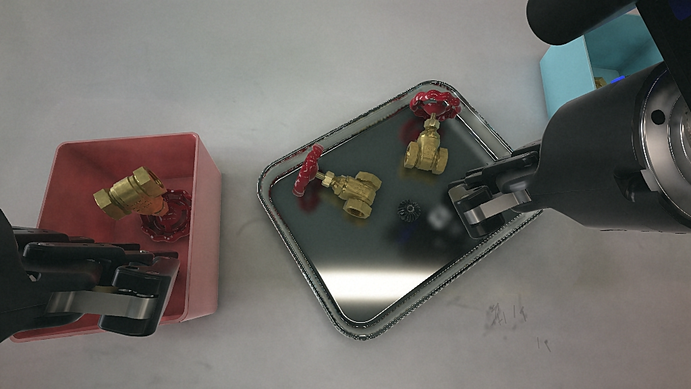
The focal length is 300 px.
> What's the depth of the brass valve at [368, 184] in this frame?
Approximately 268 millimetres.
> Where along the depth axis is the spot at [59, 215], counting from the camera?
Approximately 218 millimetres.
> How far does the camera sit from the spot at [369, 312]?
Approximately 249 millimetres.
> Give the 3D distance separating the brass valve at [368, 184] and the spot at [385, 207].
Approximately 32 millimetres.
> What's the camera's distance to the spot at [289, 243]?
Approximately 248 millimetres.
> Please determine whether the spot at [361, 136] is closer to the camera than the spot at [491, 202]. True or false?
False.
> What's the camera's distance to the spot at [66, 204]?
Approximately 224 millimetres.
